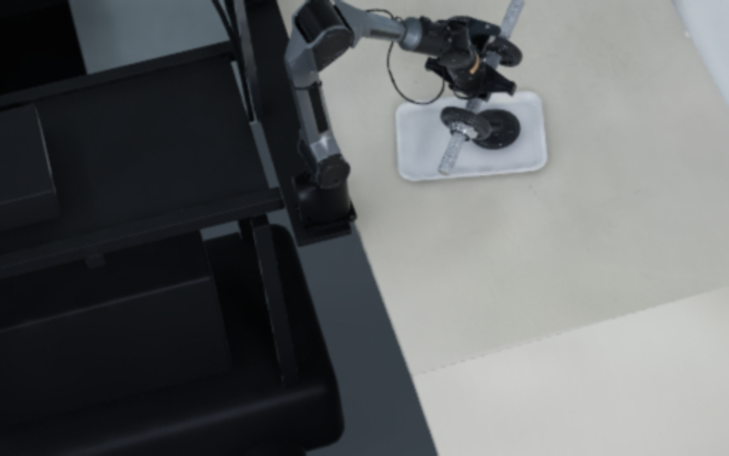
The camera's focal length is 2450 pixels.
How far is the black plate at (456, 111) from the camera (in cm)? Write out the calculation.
Real size ≈ 9.1 cm
Edges: (441, 112), (489, 132)
Size in pixels = √((489 − 441)² + (132 − 112)²) = 52 px
Distance from the camera = focal length × real size / size in pixels = 2450 × 9.1 / 52 = 428.8 cm
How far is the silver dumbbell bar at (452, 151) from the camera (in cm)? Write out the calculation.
Real size ≈ 8.1 cm
Edges: (442, 175), (461, 133)
Size in pixels = √((461 − 442)² + (175 − 133)²) = 46 px
Distance from the camera = focal length × real size / size in pixels = 2450 × 8.1 / 46 = 431.4 cm
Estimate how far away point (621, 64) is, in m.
4.493
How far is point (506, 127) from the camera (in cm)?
439.0
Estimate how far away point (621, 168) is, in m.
4.318
